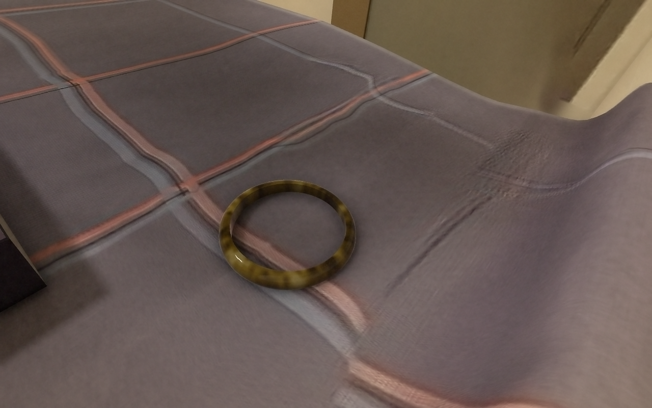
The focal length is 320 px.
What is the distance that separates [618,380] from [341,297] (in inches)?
3.35

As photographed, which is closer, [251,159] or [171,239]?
[171,239]

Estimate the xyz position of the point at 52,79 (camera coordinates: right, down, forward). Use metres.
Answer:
(-0.204, -0.093, 0.237)

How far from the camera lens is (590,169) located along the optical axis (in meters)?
0.196

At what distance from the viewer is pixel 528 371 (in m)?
0.095

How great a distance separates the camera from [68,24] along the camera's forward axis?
0.314 m

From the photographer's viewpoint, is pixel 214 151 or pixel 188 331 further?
pixel 214 151

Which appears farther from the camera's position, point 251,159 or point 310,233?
point 251,159

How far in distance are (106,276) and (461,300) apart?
0.148 meters

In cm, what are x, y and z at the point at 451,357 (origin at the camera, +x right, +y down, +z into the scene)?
(4.5, 5.6, 11.6)

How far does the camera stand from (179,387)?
0.347 feet

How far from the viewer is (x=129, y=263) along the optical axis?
0.446 ft

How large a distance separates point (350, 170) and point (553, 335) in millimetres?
122

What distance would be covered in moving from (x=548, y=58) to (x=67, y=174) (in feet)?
4.375

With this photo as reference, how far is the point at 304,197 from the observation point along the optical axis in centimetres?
17.0

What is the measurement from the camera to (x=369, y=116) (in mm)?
231

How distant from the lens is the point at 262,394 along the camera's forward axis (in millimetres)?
105
